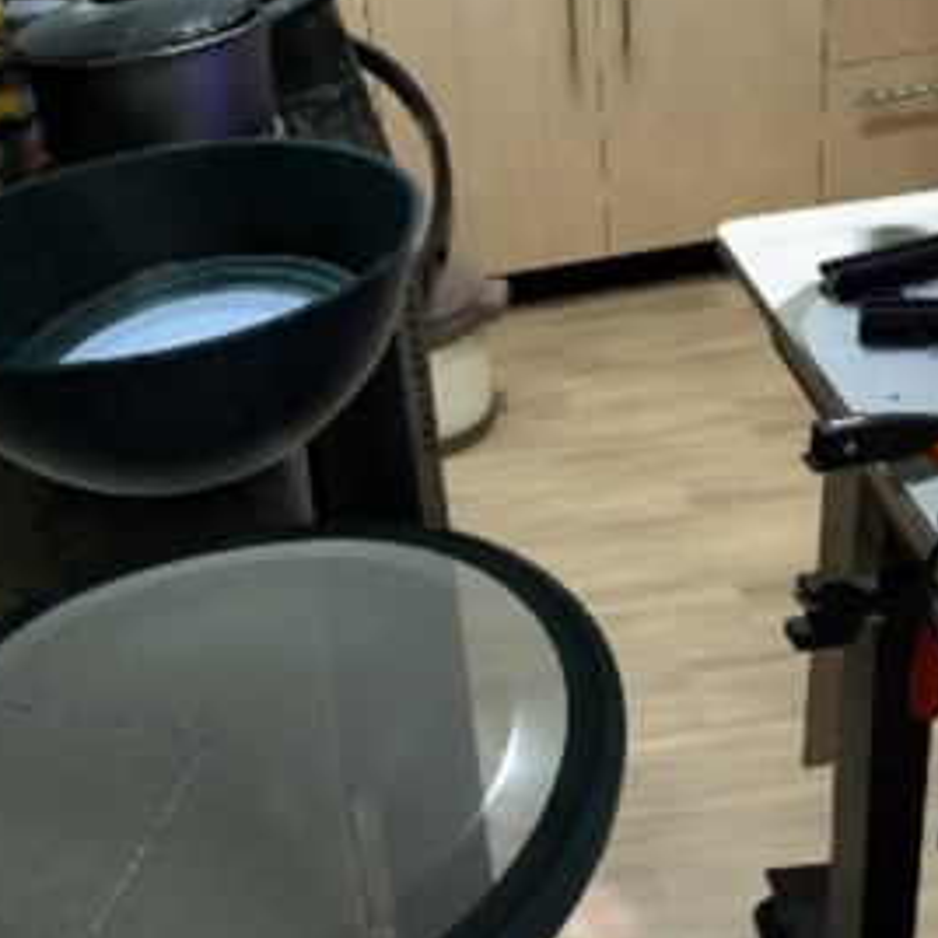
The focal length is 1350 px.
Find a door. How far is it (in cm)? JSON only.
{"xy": [687, 169], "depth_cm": 257.3}
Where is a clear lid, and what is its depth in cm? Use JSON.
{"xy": [127, 33], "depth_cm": 92.0}
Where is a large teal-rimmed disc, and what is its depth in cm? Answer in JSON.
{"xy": [400, 796], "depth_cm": 48.2}
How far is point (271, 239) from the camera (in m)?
0.848
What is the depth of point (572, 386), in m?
2.463
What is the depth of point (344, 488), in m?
1.032
